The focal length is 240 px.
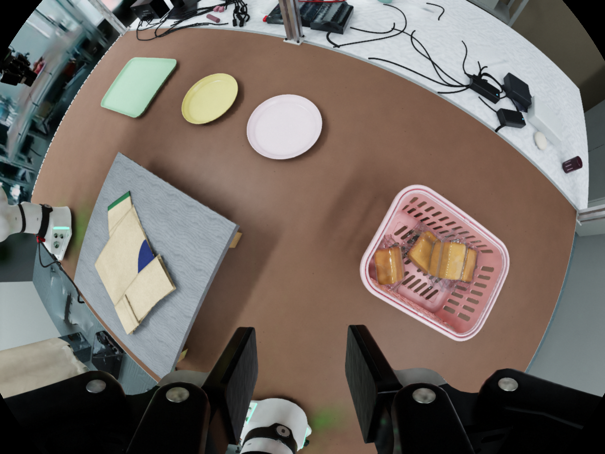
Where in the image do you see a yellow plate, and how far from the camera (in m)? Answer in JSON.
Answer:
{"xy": [212, 106], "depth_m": 0.601}

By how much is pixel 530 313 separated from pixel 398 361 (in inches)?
17.90

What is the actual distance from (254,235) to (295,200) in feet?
0.413

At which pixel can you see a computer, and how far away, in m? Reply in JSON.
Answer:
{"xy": [161, 7], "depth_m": 0.676}

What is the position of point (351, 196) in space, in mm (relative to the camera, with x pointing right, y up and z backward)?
(113, 69, -536)

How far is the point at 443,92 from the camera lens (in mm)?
530

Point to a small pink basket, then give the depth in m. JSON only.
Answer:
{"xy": [501, 255], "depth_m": 0.349}

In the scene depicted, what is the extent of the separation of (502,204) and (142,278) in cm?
92.1

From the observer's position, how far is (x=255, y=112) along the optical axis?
0.566m

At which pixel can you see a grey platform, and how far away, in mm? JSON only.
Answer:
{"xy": [158, 205], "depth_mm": 473}

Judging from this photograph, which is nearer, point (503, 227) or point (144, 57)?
point (503, 227)

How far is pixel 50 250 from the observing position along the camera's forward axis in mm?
551

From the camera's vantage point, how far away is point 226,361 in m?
0.053

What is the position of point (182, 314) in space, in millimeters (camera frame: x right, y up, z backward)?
(-256, -188, -441)

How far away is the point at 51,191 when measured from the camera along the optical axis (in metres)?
0.692

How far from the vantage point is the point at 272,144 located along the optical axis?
1.854 feet

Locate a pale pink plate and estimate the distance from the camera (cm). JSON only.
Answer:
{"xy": [286, 130], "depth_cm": 56.5}

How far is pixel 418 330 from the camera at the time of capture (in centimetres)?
48.6

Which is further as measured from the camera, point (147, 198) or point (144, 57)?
point (144, 57)

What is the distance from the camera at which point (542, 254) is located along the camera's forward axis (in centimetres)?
45.4

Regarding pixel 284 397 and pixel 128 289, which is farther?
pixel 284 397

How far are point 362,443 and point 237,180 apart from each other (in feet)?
2.657
